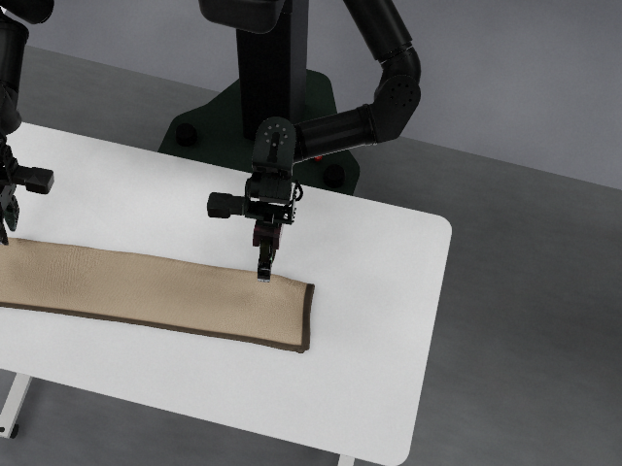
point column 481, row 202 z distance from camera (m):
3.0
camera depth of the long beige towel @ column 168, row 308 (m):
1.9
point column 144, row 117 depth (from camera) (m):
3.1
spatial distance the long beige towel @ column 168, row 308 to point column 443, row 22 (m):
1.9
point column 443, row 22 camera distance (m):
3.3
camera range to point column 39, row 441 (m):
2.5
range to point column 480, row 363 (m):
2.7
